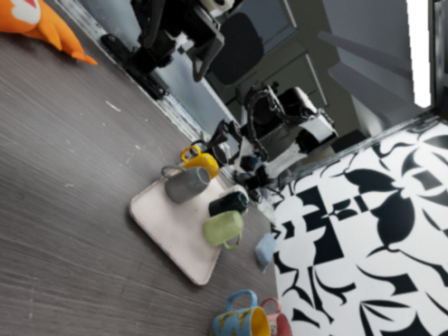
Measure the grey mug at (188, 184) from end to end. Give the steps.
Real span ≈ 11.9 cm
Endpoints: (164, 184), (209, 184)
Span in pixels = 209 − 164 = 45 px
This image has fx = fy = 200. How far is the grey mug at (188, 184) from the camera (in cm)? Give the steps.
Distance from the camera = focal length × real span ÷ span in pixels = 200 × 11.9 ÷ 45 = 52.9 cm
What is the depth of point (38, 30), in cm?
36.2
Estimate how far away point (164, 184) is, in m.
0.518
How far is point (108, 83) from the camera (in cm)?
50.6
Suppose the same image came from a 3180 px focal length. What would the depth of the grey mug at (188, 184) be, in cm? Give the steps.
Distance from the camera = focal length × real span ÷ span in pixels = 3180 × 11.9 ÷ 45 = 840.9 cm
